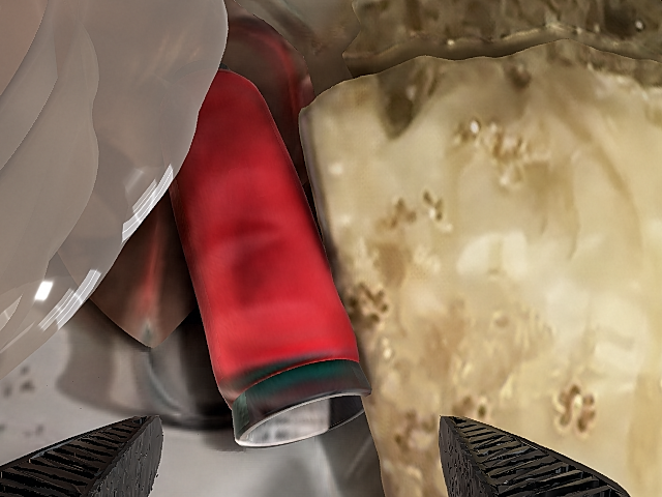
Query: How far above or below the gripper's pointing line does the red cylinder sit in the in-hand camera?
Result: up: 3.7 cm
Query: How far above or below the gripper's pointing line does the spot at (299, 16) sit in the in-hand camera?
Result: up: 10.3 cm
Query: How far above or below the gripper's pointing line does the spot at (615, 30) sit in the in-hand camera?
Result: up: 9.7 cm
